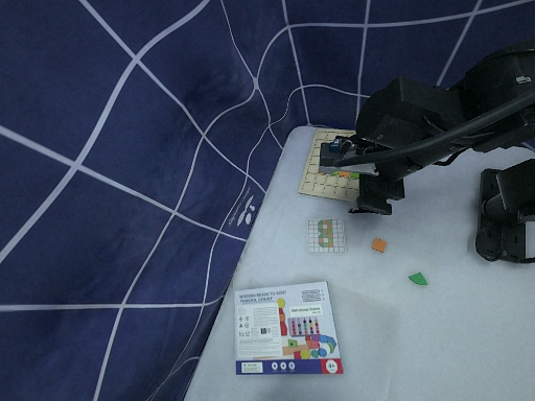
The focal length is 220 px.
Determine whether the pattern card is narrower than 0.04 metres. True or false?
False
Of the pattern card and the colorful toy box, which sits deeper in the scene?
The pattern card
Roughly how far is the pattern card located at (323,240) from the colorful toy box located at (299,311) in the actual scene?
0.174 metres
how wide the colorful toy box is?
0.222 metres
